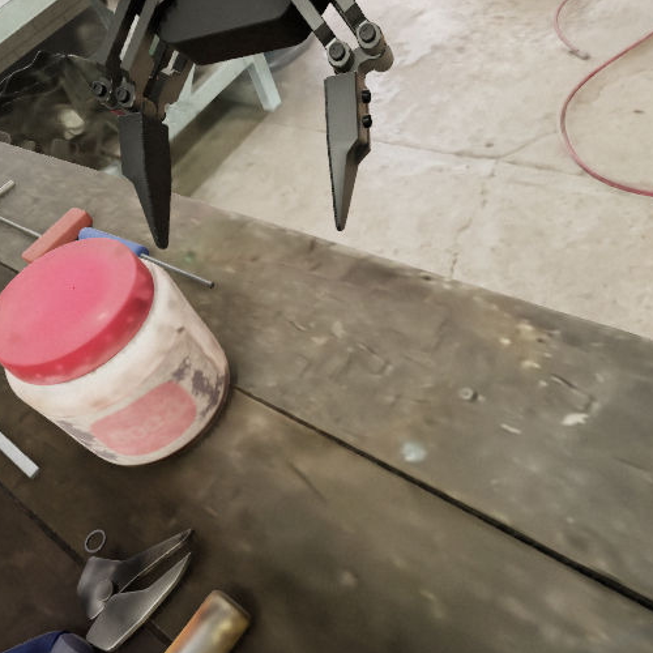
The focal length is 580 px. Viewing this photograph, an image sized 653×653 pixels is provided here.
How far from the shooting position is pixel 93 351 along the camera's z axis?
314 millimetres

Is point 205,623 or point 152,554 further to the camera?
point 152,554

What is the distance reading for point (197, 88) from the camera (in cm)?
204.6

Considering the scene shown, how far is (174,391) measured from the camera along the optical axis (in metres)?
0.35

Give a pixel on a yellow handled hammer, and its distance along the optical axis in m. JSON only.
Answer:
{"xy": [203, 643], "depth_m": 0.285}

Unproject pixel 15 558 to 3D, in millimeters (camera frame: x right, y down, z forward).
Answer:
(-208, 155, 378)

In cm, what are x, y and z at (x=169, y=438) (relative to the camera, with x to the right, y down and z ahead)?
(-10.2, 7.3, 36.9)

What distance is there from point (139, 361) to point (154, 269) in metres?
0.07

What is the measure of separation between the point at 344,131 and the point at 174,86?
0.332ft

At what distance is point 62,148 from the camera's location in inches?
71.43

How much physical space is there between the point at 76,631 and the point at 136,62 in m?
0.31

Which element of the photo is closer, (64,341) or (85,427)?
(64,341)

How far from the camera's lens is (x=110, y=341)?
1.041ft

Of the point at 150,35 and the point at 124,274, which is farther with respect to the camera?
the point at 124,274

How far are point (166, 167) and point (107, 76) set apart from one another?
1.76 inches

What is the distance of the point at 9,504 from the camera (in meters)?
0.41

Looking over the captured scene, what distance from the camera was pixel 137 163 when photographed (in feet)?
0.88

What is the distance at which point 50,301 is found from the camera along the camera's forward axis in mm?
338
